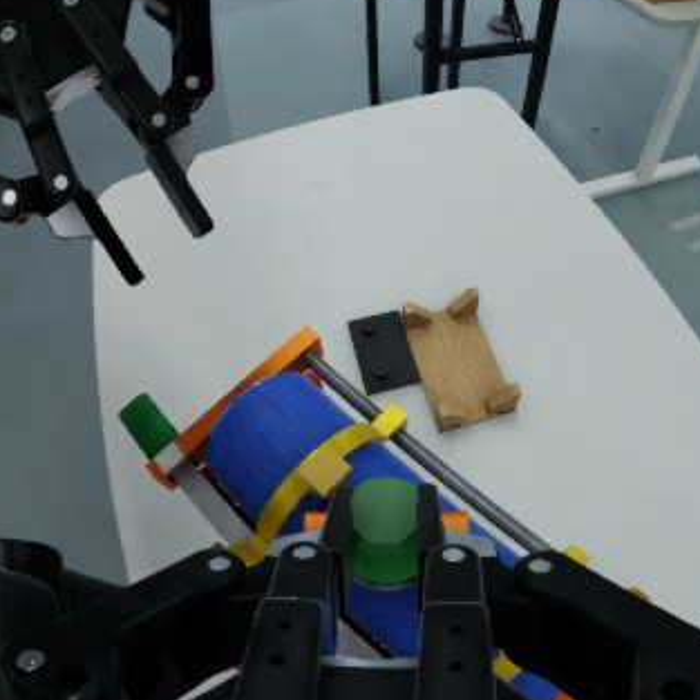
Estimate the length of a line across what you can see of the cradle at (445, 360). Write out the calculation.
Actual size: about 12.3 cm
Endpoints: (364, 384), (491, 348)
Size in the image = sqrt((491 - 364)^2 + (384 - 348)^2) = 132 px
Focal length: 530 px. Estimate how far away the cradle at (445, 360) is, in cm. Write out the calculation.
Distance from the camera = focal length * actual size / size in the image = 530 * 12.3 / 132 = 49.4 cm
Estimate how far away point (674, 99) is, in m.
1.392
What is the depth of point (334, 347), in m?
0.500
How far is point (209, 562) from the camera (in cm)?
10.0
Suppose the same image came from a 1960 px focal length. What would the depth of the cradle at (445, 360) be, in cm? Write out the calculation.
Distance from the camera = focal length * actual size / size in the image = 1960 * 12.3 / 132 = 182.6 cm
